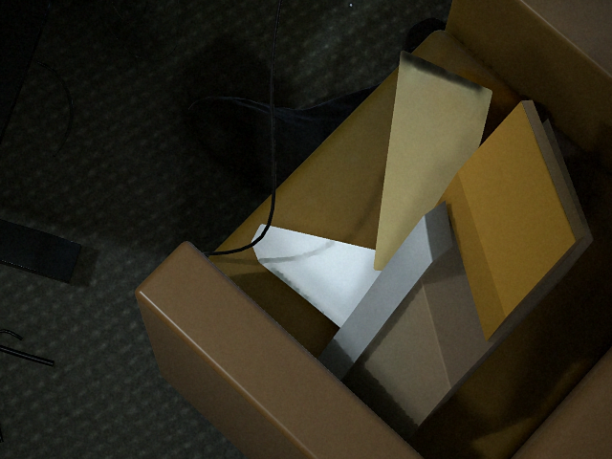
line length the spot at pixel (464, 130) to the spot at pixel (448, 298) (meters) = 0.27
the spot at pixel (256, 260) distance to camera (meters) = 2.41
the spot at pixel (409, 106) z distance from camera (meters) = 2.32
distance from camera to the spot at pixel (546, 247) (meters) = 2.12
real distance the spot at pixel (256, 260) to the spot at pixel (546, 247) (meters) = 0.48
